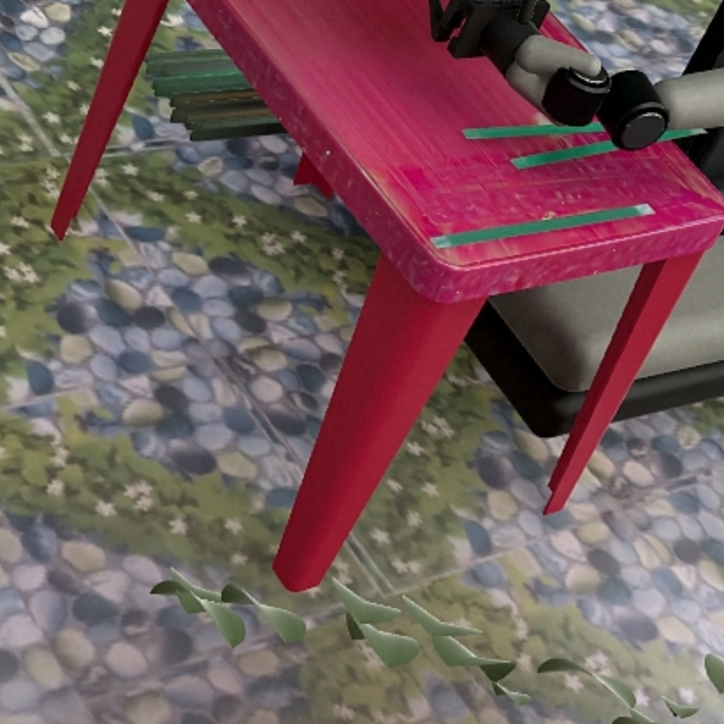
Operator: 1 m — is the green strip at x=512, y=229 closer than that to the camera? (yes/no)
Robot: No
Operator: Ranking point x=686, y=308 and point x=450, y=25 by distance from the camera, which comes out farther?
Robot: Point x=686, y=308
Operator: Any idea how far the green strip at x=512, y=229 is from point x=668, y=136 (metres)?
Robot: 0.32 m
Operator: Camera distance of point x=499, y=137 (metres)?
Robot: 1.86 m
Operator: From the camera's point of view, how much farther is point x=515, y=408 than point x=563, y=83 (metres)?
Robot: 0.50 m
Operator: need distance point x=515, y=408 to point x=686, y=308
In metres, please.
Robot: 0.26 m
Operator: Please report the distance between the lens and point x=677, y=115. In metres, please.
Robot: 1.76 m
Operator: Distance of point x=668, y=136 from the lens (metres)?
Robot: 1.97 m
